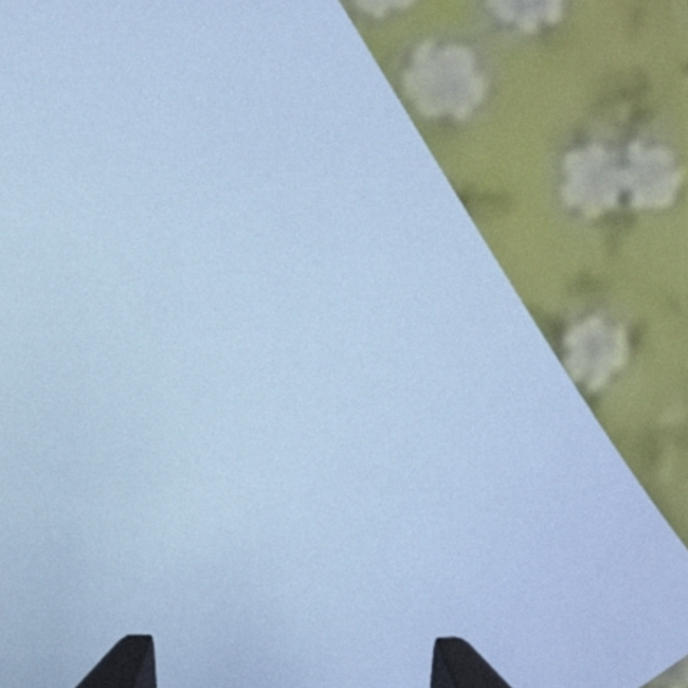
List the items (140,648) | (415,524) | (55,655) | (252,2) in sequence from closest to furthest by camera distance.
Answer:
(140,648), (55,655), (415,524), (252,2)

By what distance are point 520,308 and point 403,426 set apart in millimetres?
43

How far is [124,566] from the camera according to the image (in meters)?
0.238

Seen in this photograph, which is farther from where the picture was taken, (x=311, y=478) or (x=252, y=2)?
(x=252, y=2)

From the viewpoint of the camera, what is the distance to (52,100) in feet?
0.844

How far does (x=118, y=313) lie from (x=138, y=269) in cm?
1.1

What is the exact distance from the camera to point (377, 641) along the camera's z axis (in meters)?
0.245

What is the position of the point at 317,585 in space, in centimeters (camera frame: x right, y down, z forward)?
(-0.6, 5.5, 24.5)

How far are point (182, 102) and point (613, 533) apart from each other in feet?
0.483

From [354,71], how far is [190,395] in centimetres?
9.3

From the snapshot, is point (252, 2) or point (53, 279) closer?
point (53, 279)

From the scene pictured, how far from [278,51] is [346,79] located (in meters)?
0.018

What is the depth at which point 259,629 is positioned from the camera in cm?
24.1

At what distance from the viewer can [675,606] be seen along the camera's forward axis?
0.253 meters

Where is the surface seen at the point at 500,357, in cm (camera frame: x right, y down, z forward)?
(3.8, 0.3, 26.6)

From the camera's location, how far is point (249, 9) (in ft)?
0.893

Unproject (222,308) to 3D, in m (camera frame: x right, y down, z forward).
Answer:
(-0.029, -0.008, 0.255)

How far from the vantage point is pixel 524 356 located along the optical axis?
0.267 m

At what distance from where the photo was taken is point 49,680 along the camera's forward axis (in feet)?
0.755

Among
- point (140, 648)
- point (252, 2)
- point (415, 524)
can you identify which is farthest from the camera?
point (252, 2)

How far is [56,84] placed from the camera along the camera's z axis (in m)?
0.258

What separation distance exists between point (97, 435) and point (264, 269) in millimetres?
56
